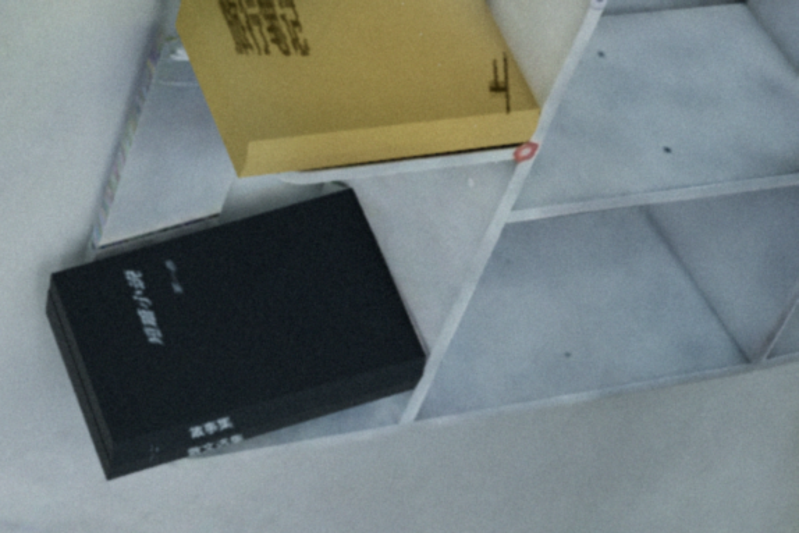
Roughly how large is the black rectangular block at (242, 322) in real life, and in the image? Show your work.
Actual span ≈ 23.1 cm
Edges: (78, 371), (393, 279)
Apparent span = √((393 − 78)² + (371 − 279)²) = 328 px
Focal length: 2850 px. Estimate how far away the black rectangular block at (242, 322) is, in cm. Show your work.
Depth = focal length × actual span / apparent span = 2850 × 23.1 / 328 = 200.7 cm
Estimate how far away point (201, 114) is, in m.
1.897
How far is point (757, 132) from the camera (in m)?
1.989
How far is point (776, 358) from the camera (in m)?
2.157
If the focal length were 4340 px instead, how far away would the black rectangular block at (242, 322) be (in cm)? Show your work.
Depth = focal length × actual span / apparent span = 4340 × 23.1 / 328 = 305.7 cm
